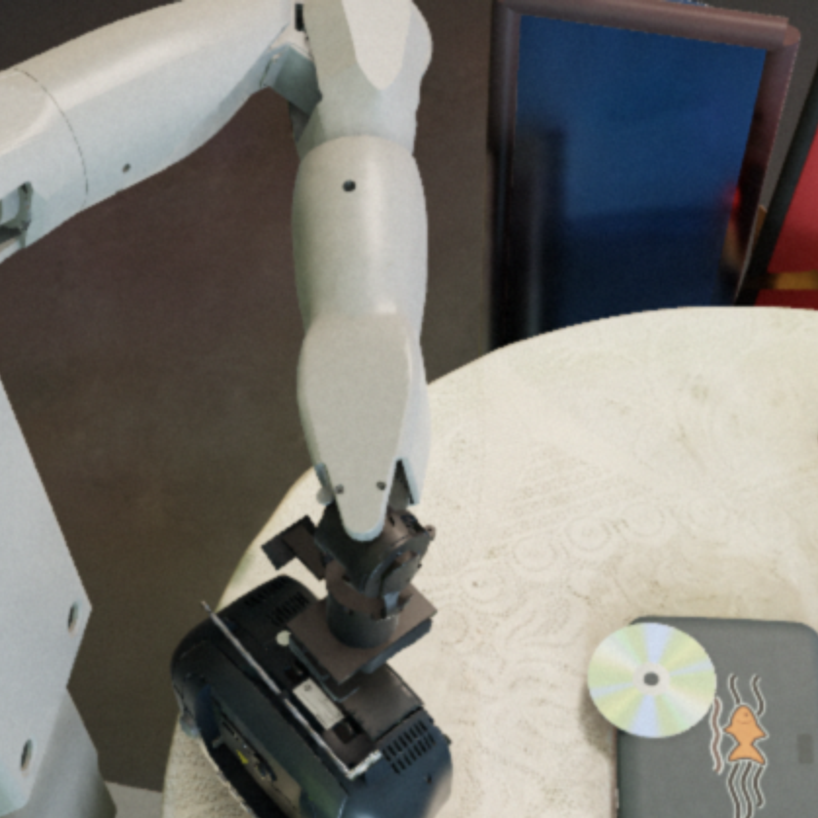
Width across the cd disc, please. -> 0.12 m.
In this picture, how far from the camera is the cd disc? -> 1.49 m.
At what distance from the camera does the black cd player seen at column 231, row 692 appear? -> 1.35 m.
